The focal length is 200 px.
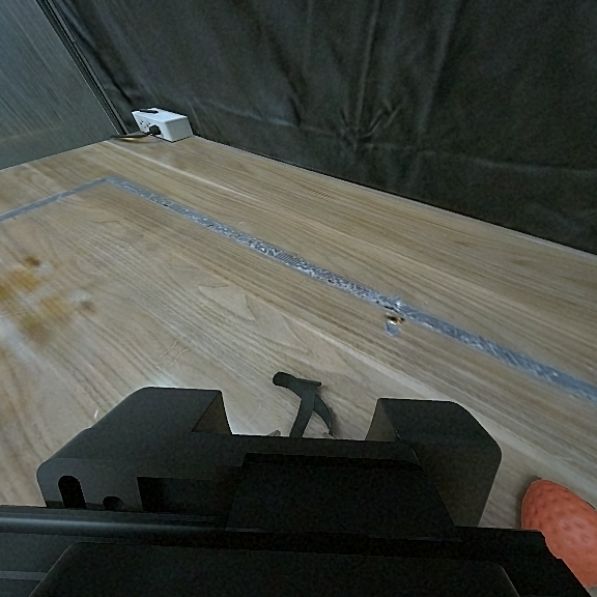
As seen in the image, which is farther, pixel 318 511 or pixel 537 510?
pixel 537 510

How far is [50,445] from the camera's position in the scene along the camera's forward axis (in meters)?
0.187

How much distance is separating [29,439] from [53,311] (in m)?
0.138

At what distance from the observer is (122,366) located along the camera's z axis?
0.219 metres

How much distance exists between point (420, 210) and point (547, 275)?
20.5cm

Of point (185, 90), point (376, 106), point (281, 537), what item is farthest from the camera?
point (185, 90)

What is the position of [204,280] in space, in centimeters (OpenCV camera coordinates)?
(-12.0, -2.9, 27.7)

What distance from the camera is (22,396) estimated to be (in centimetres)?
20.9

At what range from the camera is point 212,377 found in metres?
0.209

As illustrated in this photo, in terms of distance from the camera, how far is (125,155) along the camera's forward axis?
499 mm

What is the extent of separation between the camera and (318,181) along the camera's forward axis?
418 mm

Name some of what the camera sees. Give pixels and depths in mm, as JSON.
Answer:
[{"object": "white box", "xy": [169, 131], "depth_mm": 524}]

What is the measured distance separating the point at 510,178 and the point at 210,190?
1.704 feet

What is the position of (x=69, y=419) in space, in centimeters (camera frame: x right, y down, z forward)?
(-19.2, 10.0, 19.6)

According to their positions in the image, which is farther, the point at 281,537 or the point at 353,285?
the point at 353,285

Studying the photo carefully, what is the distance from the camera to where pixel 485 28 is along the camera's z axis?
0.650ft

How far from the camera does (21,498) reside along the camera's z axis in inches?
6.72

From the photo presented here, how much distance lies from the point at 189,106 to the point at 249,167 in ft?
0.850
